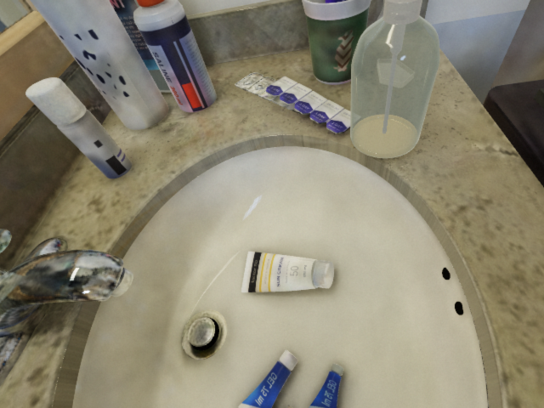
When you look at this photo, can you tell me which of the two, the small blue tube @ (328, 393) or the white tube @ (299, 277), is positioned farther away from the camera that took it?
The white tube, by depth.

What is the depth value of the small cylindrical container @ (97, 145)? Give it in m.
Estimated at 0.340 metres.

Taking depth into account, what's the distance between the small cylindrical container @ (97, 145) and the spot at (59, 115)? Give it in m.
It comes to 0.046 metres.

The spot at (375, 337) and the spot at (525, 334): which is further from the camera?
Farther: the spot at (375, 337)

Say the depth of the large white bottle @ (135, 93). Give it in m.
It's 0.395 metres away.

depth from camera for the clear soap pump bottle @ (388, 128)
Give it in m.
I'd say 0.271 metres.

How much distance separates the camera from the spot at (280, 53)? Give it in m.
Its depth is about 0.506 metres.

